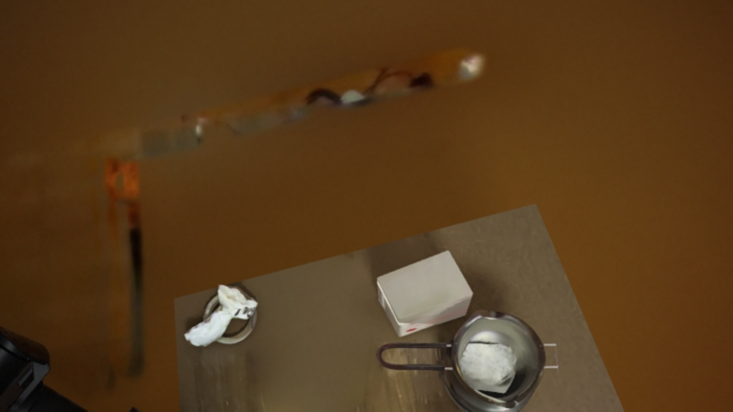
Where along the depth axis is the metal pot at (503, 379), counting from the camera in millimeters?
1023

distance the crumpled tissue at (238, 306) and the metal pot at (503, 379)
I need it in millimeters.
476

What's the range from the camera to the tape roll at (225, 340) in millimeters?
1157

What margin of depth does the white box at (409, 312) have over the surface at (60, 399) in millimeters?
145

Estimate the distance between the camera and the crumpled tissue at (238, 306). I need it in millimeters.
1157

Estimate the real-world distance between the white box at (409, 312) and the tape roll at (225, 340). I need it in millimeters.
349

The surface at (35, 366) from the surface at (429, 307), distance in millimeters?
574

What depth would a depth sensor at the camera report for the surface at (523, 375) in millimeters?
1025

